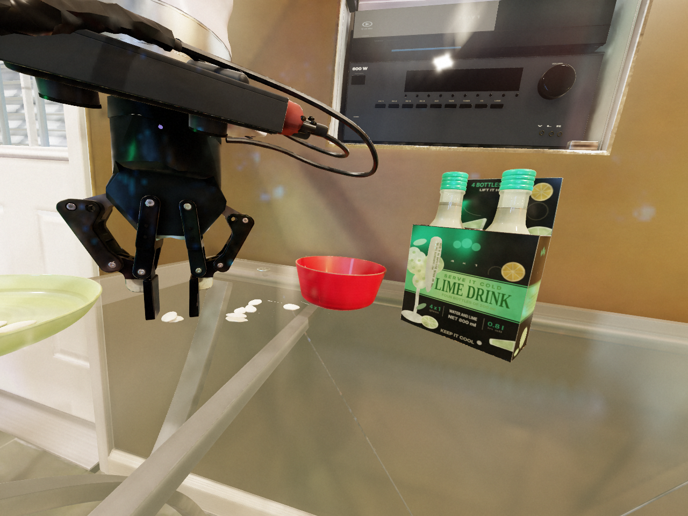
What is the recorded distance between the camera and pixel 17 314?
0.677ft

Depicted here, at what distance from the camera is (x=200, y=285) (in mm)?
228

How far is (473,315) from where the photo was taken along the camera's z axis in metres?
0.229

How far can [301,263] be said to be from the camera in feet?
1.107

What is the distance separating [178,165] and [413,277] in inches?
9.31

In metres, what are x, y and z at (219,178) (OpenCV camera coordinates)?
(-0.112, -0.072, 0.217)

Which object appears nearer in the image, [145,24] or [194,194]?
[145,24]

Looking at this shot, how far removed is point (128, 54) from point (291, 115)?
80 mm

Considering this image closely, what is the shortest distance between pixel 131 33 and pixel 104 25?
0.015 meters

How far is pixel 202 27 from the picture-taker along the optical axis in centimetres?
17.1

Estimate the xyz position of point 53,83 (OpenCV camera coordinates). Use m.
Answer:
(-0.138, -0.083, 0.115)

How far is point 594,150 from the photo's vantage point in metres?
0.399

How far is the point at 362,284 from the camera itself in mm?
277

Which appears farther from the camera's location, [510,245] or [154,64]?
[510,245]

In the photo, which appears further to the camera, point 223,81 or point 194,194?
point 194,194

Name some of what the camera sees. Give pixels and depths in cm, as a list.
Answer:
- bottle carrier box (497, 301): 21.5 cm
- red bowl (348, 289): 27.4 cm

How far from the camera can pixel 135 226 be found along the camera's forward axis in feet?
0.650
